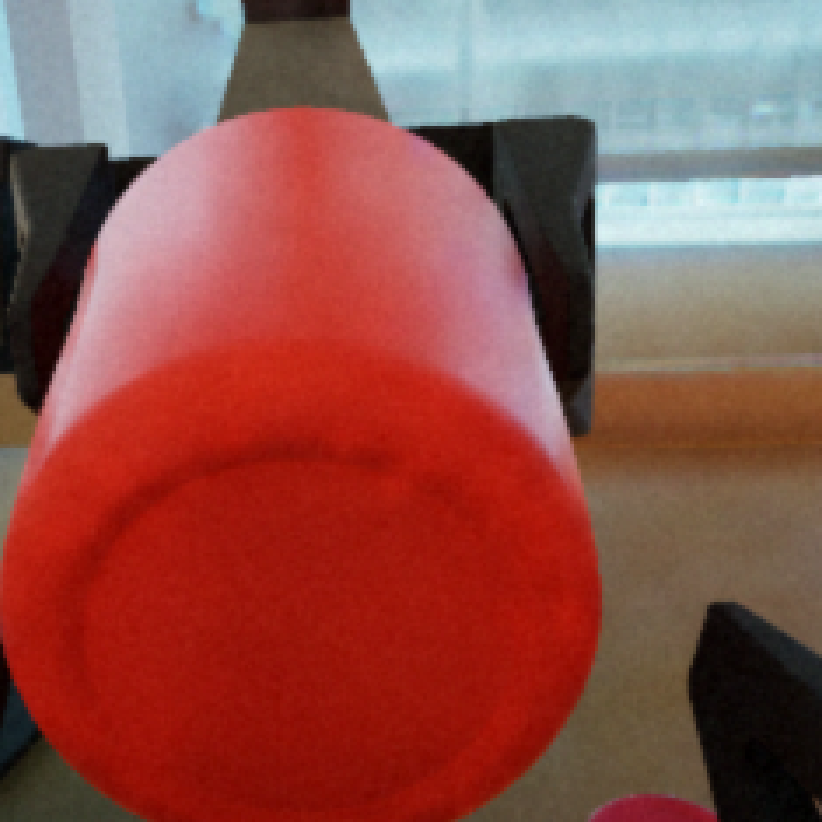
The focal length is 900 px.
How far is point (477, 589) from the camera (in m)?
0.07
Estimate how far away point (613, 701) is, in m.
0.45
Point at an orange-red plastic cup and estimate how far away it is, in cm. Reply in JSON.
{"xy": [404, 554], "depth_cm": 7.4}
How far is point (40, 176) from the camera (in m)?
0.17
